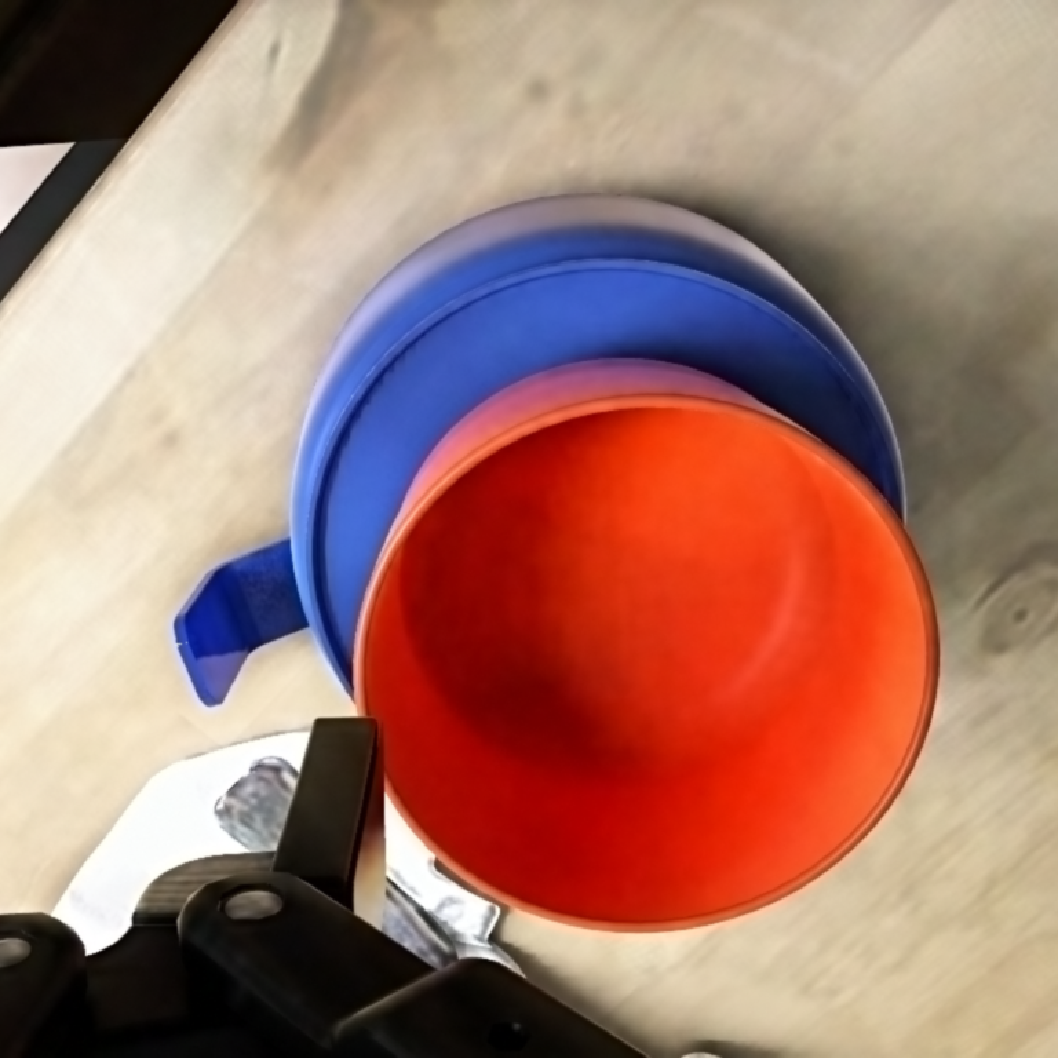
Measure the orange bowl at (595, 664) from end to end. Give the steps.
Real span ≈ 7.5 cm
Edge pixels: (389, 529), (903, 786)
Span in the image = √((903 - 389)² + (786 - 529)²) = 575 px
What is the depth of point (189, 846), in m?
0.29
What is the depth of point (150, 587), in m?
0.28
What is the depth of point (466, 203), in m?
0.26
